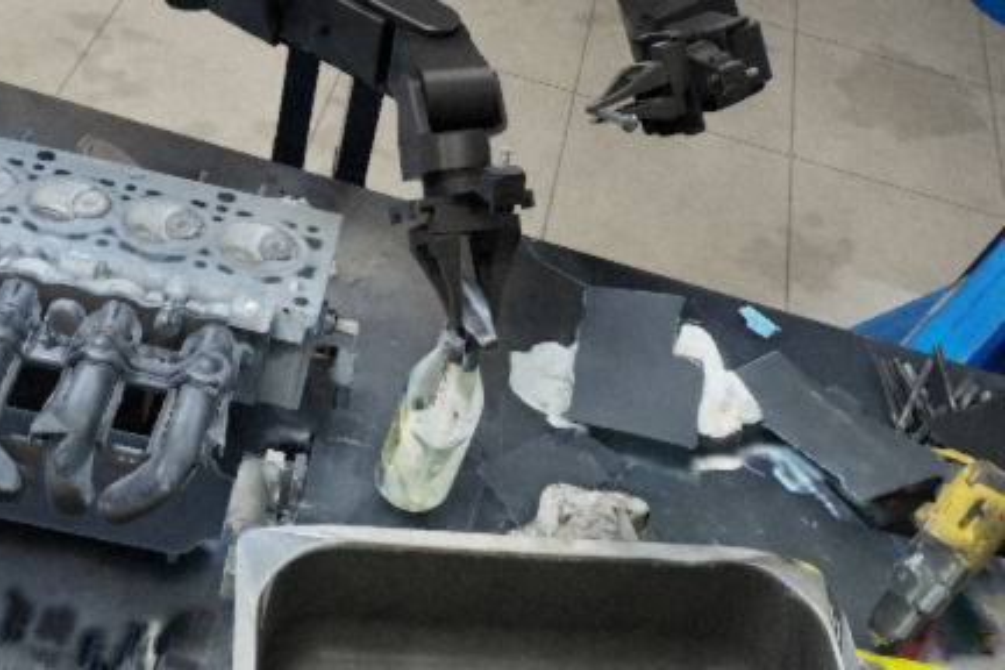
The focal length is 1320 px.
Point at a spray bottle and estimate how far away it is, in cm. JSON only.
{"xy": [417, 485], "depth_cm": 116.6}
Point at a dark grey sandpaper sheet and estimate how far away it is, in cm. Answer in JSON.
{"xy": [650, 387], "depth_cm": 135.8}
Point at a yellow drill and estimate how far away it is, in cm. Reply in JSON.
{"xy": [934, 568], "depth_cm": 116.3}
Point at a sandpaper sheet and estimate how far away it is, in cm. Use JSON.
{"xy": [894, 464], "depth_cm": 130.1}
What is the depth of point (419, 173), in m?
1.012
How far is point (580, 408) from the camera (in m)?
1.320
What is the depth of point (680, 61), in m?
1.267
